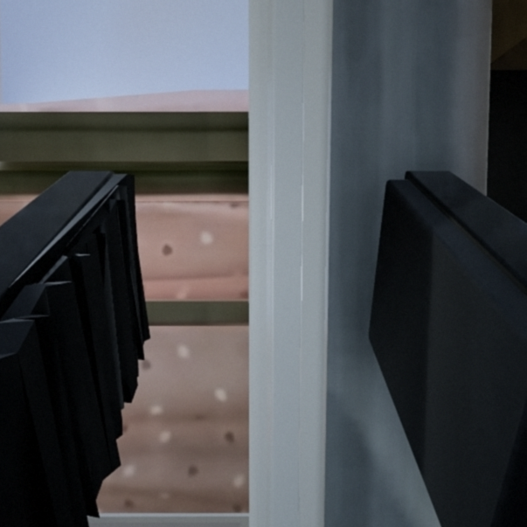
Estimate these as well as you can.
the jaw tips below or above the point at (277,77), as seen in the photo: below
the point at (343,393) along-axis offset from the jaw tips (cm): 2.1
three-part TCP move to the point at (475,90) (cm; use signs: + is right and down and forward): 4.8, -2.0, 4.6
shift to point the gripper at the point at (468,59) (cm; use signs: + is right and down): 4.6, -2.6
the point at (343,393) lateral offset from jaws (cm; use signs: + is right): 2.0
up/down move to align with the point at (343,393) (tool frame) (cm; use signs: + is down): 4.2
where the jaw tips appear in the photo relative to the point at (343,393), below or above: above
